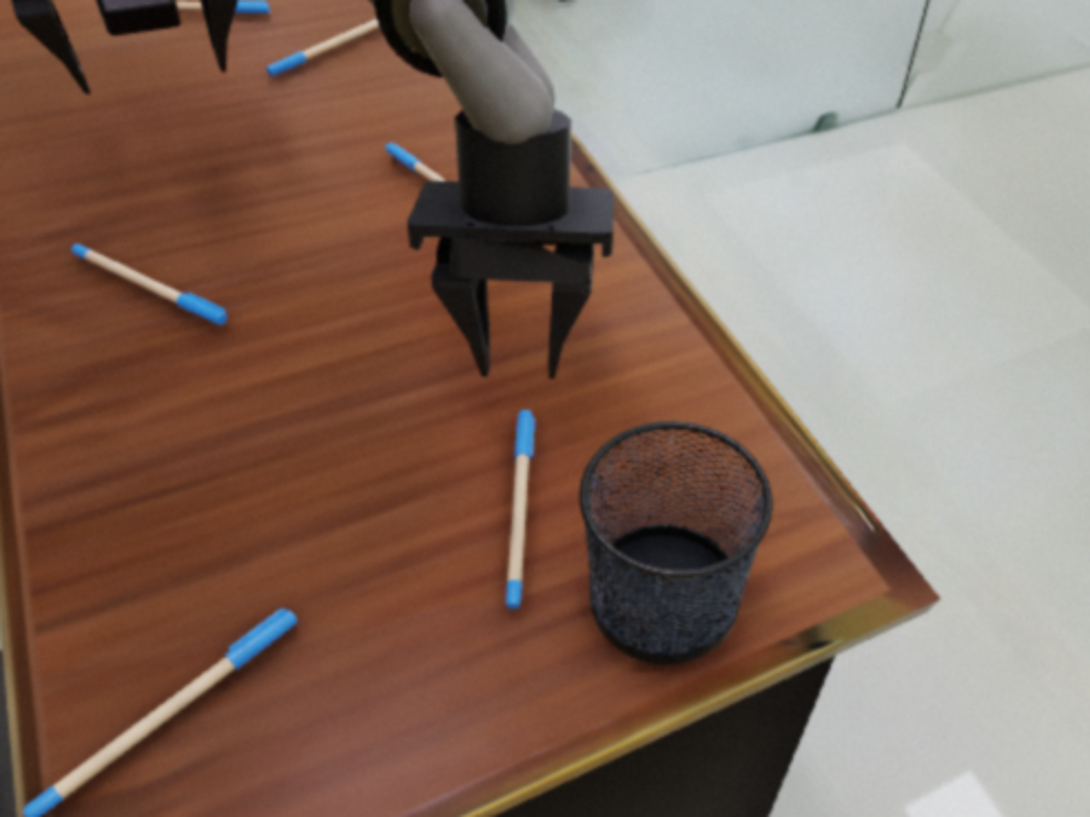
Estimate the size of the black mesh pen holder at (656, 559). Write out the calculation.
Physical span ~ 12.6 cm
Edge pixels: (622, 652), (701, 425)
Span in pixels = sqrt((701 - 622)**2 + (652 - 425)**2) = 240 px
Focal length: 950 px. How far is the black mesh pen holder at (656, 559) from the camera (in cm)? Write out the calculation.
Depth = focal length * physical span / span in pixels = 950 * 12.6 / 240 = 49.9 cm
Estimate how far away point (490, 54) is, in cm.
42.5
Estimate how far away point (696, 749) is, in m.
0.625
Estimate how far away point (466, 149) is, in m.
0.463
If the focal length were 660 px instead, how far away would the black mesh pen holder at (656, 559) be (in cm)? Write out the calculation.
Depth = focal length * physical span / span in pixels = 660 * 12.6 / 240 = 34.6 cm
